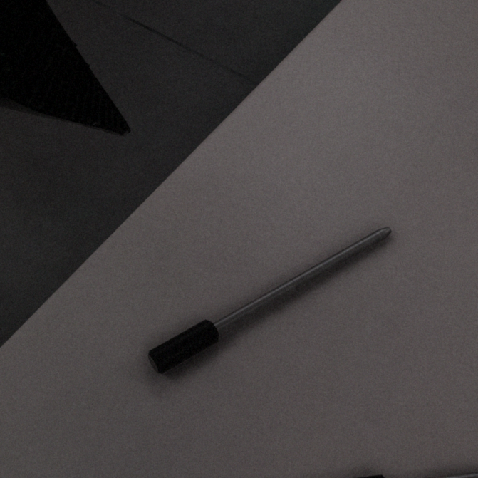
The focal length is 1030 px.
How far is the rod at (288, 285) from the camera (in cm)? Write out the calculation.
Physical span ≈ 14.5 cm
Edge pixels: (151, 364), (390, 228)
Span in the image = √((390 − 151)² + (364 − 228)²) = 275 px
Depth = focal length × physical span / span in the image = 1030 × 14.5 / 275 = 54.3 cm
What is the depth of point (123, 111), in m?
1.682
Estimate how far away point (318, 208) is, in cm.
55.7
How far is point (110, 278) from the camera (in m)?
0.539
